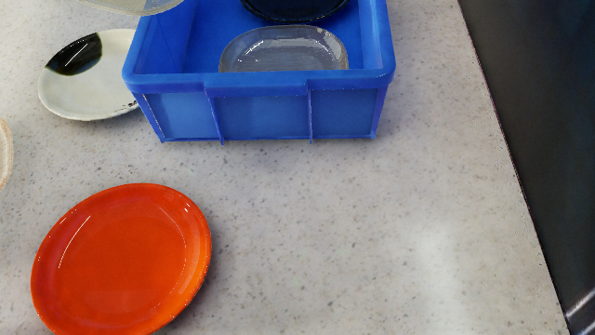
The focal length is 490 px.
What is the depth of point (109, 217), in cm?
45.8
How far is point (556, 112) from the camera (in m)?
0.400
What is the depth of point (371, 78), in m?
0.421
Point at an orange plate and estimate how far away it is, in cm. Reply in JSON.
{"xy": [81, 273], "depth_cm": 42.6}
